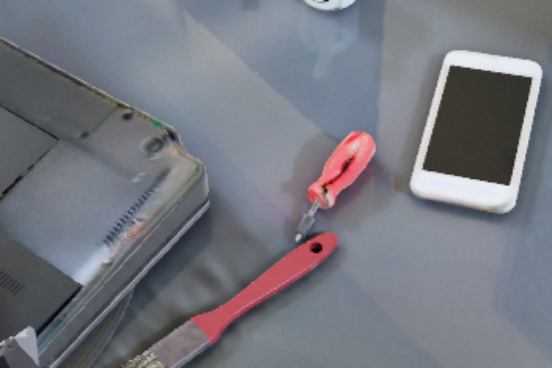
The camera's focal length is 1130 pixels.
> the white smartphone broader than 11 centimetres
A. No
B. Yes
A
